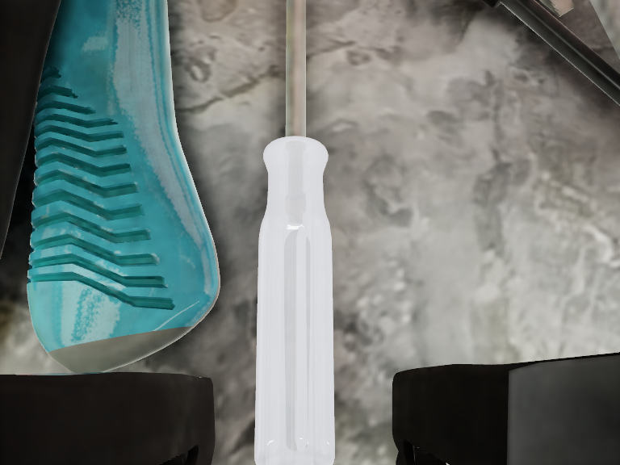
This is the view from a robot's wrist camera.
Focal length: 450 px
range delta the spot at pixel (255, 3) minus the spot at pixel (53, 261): 1.1 inches
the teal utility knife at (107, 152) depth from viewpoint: 3.7 inches
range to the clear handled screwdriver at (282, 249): 3.5 inches
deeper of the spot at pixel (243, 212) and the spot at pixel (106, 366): the spot at pixel (243, 212)
